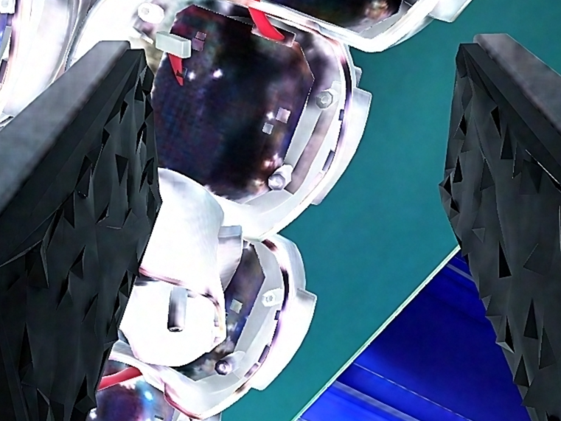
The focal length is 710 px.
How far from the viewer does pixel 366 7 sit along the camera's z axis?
0.199 meters

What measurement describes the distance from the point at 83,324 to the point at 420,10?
132 millimetres

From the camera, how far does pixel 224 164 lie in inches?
9.21

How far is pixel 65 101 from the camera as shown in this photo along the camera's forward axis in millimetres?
67

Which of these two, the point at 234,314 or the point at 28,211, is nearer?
the point at 28,211

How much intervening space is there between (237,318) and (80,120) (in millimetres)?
200

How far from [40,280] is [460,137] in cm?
5.3

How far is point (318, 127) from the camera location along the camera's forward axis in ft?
0.722

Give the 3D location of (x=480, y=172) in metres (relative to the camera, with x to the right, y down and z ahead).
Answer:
(0.021, -0.004, 0.076)

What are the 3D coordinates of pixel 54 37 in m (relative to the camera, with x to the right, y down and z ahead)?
(-0.065, -0.050, 0.201)

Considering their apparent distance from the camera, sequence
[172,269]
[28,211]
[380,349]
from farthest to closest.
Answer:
[380,349] > [172,269] > [28,211]

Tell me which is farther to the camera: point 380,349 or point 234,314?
point 380,349

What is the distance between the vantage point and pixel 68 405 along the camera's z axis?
0.056 m

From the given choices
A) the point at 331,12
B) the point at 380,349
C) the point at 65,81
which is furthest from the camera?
the point at 380,349

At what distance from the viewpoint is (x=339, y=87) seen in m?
0.217

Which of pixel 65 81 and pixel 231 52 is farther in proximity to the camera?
pixel 231 52

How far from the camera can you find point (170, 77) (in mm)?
230

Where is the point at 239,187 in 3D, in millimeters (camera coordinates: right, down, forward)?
(-14, -8, 235)

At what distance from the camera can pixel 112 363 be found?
283 millimetres

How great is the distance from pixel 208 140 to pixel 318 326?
17.0 centimetres

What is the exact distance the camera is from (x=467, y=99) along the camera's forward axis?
0.265 feet

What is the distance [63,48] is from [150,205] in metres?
0.133
